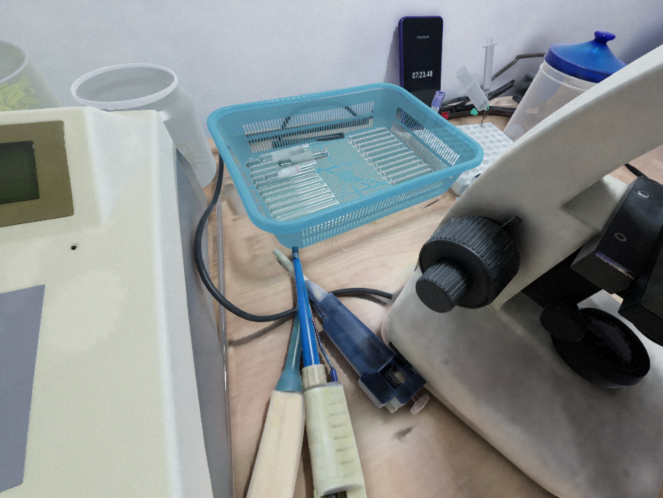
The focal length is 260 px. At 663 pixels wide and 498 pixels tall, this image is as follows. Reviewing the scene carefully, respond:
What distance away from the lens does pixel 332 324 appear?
24.0 centimetres

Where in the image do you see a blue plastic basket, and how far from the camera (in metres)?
(229, 116), 0.358 metres

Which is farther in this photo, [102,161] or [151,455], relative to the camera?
[102,161]

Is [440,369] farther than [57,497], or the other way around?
[440,369]

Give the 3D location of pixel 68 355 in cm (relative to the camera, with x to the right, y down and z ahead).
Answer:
(-12.4, 5.1, 13.6)

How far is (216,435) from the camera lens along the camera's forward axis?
177 mm

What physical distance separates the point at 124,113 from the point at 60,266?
0.433 feet

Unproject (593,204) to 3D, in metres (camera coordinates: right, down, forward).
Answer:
(0.146, -0.024, 0.133)

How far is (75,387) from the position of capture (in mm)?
130

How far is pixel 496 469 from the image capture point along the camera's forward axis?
19.4 centimetres

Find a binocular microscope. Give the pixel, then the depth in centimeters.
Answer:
(537, 372), 18.2 centimeters

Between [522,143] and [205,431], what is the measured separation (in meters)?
0.242

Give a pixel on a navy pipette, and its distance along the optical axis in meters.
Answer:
(382,364), 0.218 meters

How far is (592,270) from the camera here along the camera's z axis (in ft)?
0.392

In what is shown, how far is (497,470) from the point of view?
0.636 feet

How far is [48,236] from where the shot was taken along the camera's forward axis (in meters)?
0.161

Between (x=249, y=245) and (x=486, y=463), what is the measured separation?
0.301 m

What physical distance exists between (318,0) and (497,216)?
37.7 centimetres

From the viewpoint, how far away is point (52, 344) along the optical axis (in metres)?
0.137

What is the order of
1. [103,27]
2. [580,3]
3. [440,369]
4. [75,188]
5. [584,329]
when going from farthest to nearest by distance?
[580,3] → [103,27] → [440,369] → [75,188] → [584,329]
